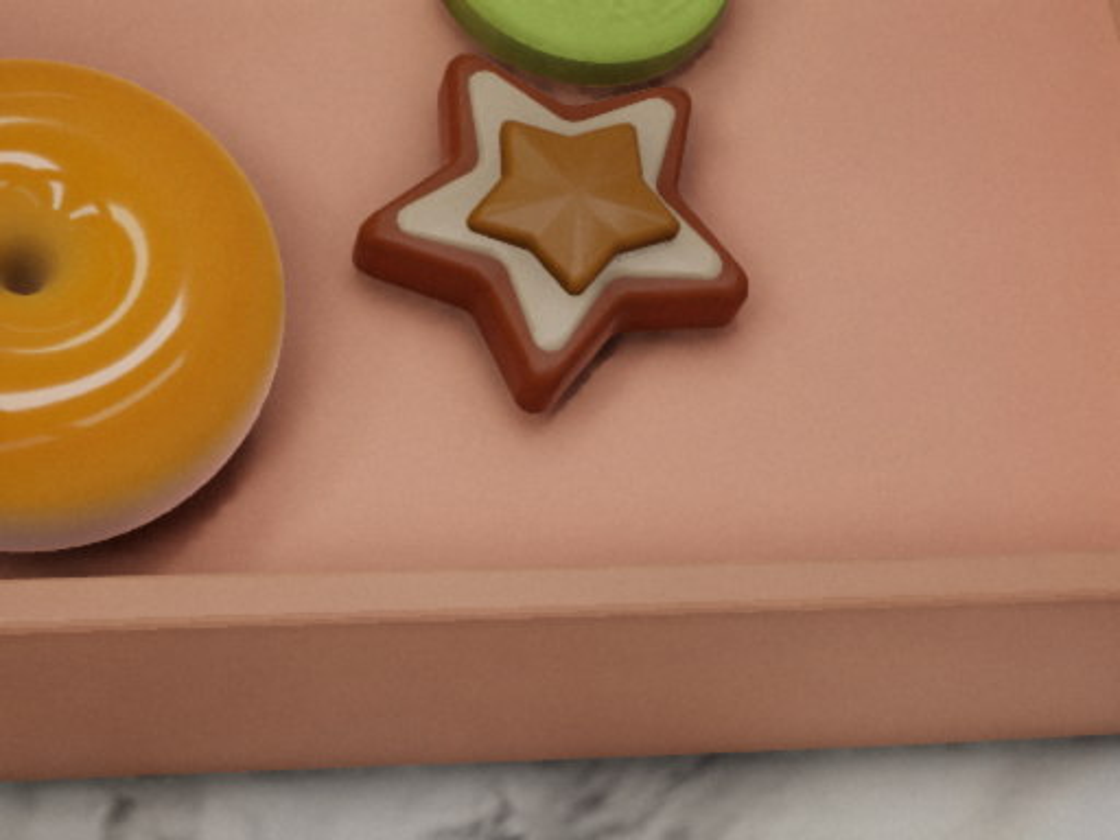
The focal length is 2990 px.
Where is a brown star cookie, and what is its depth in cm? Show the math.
Pixel: (567, 246)
Endpoints: (437, 108), (697, 330)
Size in pixels = sqrt((697 - 437)**2 + (330 - 108)**2) = 342 px
Physical size ~ 4.7 cm
Distance from the camera = focal length * physical size / size in pixels = 2990 * 4.7 / 342 = 41.1 cm
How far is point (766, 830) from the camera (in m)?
0.402
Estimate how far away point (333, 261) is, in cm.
40.7
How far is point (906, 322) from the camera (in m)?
0.421
